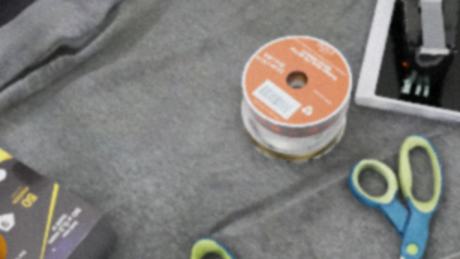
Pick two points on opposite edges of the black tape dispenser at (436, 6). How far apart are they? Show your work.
Physical size ~ 5.6 cm
Edges: (400, 5), (458, 7)
Size in pixels = sqrt((458 - 400)**2 + (7 - 5)**2) = 58 px
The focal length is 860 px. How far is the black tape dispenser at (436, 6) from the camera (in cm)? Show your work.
Depth = focal length * physical size / size in pixels = 860 * 5.6 / 58 = 83.0 cm
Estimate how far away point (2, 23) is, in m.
0.90
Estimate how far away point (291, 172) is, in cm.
80.0
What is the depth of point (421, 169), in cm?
80.4
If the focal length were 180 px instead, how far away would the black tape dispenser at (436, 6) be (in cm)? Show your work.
Depth = focal length * physical size / size in pixels = 180 * 5.6 / 58 = 17.4 cm
